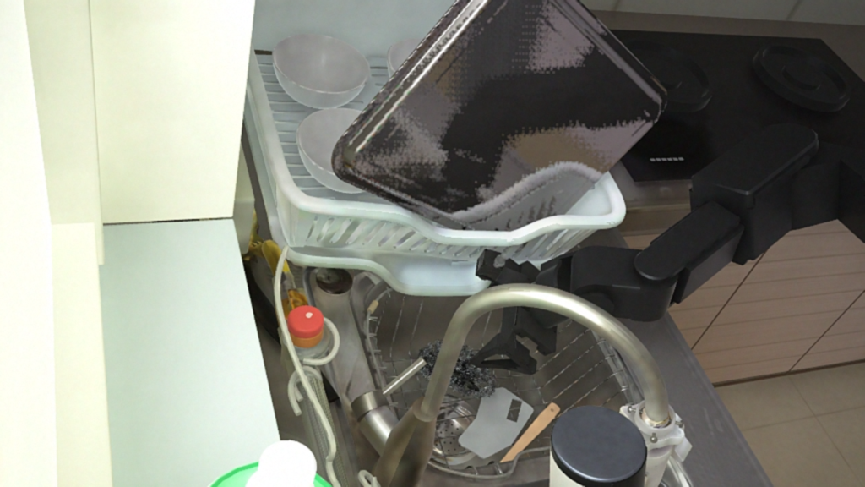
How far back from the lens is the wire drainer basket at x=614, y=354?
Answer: About 1013 mm.
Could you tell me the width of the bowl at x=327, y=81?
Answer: About 139 mm.
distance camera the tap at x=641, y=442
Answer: About 561 mm.
